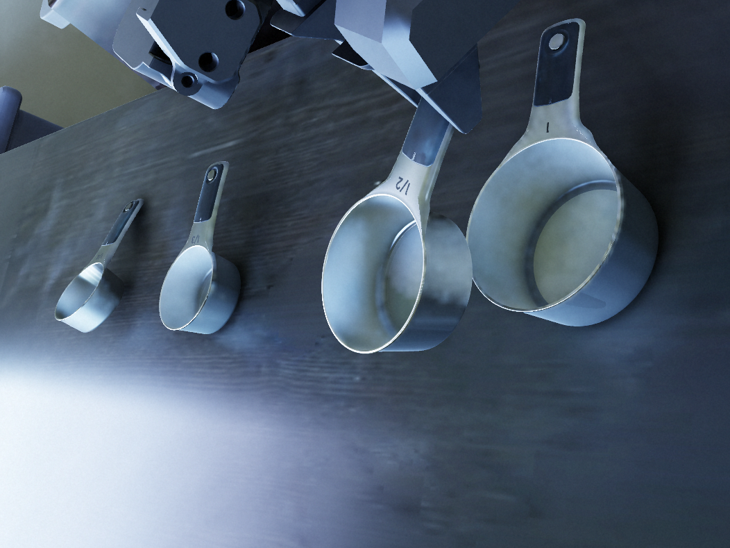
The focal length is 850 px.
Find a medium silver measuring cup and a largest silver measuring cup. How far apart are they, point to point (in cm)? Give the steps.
Medium silver measuring cup: pixel (370, 290), depth ≈ 42.5 cm
Largest silver measuring cup: pixel (565, 211), depth ≈ 44.7 cm
Offset in the image plane ≈ 10.8 cm
Depth offset = 44.7 − 42.5 = 2.2 cm
Distance = √(offset in the image plane² + depth offset²) = √(10.8² + 2.2²) = 11.0 cm
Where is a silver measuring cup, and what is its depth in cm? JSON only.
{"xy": [91, 289], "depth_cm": 75.5}
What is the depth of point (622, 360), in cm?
40.1
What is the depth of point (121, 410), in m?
0.685
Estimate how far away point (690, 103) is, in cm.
41.8
